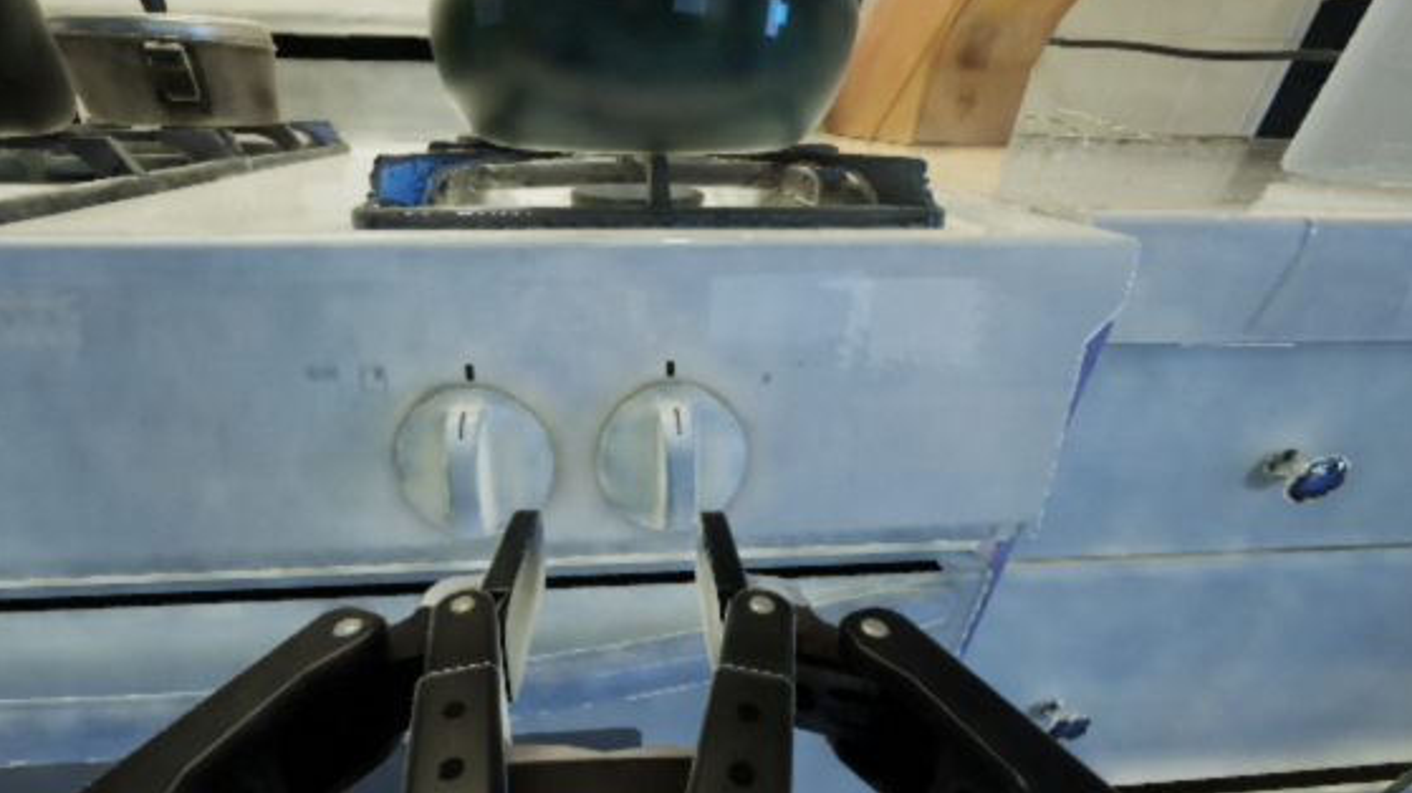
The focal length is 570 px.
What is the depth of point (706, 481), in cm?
21.7
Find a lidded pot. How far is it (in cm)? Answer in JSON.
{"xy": [210, 89], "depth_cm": 45.0}
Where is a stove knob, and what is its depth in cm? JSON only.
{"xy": [675, 478], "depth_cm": 19.6}
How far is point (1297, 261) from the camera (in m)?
0.26
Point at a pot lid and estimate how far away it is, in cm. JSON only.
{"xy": [193, 23], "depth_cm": 42.7}
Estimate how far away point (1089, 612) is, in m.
0.40
